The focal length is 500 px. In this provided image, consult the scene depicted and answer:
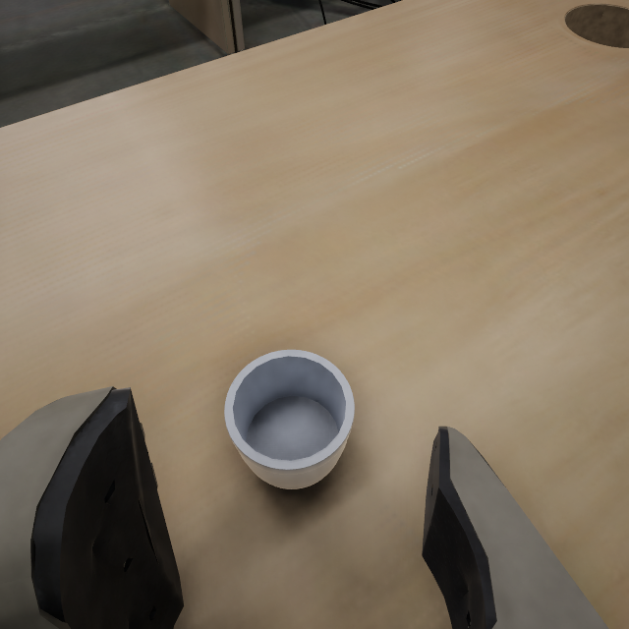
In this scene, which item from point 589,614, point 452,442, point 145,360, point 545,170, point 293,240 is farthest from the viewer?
point 545,170

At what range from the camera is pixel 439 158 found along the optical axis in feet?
0.653

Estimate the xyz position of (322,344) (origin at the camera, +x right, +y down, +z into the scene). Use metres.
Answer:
(0.002, 0.009, 0.149)

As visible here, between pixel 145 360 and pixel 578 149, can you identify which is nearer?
pixel 145 360

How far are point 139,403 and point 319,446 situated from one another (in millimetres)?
52

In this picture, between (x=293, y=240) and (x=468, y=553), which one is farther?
(x=293, y=240)

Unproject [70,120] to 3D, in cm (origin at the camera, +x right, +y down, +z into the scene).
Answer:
(-10.5, -8.4, 21.4)

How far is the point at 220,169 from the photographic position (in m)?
0.195

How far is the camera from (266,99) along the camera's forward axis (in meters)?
0.223

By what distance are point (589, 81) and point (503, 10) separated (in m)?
0.075

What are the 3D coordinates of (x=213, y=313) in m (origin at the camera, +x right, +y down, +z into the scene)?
(-0.031, 0.000, 0.155)

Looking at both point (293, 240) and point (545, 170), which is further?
point (545, 170)

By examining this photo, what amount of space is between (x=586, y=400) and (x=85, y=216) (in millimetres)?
174

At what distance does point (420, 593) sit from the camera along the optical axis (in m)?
0.111

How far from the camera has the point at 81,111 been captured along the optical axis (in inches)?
8.58

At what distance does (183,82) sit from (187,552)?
0.203 metres

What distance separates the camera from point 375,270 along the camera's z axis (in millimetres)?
165

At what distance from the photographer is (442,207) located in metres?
0.183

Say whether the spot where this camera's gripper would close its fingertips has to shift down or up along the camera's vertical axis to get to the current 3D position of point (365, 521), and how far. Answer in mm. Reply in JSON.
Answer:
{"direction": "down", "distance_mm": 26}

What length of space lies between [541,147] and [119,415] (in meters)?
0.198

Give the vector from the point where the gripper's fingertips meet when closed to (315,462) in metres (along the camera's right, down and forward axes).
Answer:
(0.003, 0.008, 0.003)

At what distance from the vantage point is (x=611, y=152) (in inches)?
7.92

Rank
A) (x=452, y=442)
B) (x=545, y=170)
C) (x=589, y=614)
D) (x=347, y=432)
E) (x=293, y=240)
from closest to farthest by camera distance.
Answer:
(x=589, y=614), (x=452, y=442), (x=347, y=432), (x=293, y=240), (x=545, y=170)

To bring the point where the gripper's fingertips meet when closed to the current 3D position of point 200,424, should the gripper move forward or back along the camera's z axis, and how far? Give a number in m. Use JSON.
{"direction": "forward", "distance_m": 0.033}

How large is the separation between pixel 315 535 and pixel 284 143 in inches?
5.93

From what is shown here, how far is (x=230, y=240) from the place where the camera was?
0.173 meters

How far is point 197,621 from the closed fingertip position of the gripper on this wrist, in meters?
0.049
